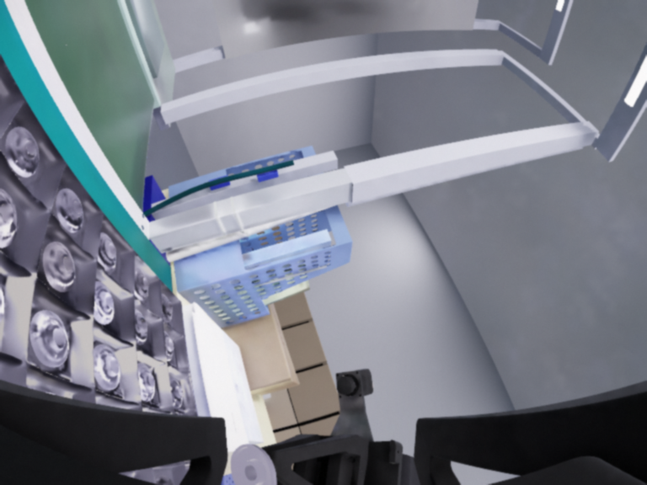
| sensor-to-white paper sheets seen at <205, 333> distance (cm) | 49.4 |
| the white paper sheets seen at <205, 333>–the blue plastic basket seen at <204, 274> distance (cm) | 10.5 |
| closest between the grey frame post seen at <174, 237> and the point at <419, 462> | point at <419, 462> |
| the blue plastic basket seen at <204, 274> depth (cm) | 54.2 |
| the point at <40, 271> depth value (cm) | 17.0 |
